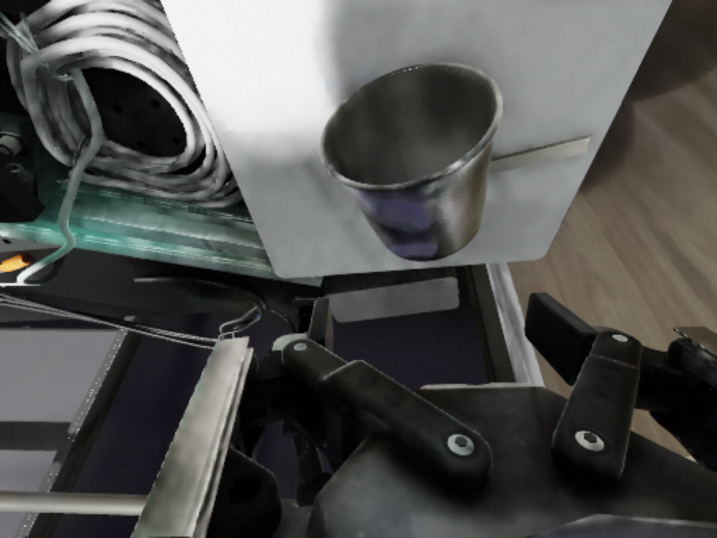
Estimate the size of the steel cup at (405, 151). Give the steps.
True size ≈ 8.3 cm
Endpoints: (388, 249), (422, 64)
Size in pixels = √((422 - 388)² + (249 - 64)²) = 188 px
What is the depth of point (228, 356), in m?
0.100
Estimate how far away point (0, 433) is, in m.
0.911
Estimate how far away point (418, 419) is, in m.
0.076
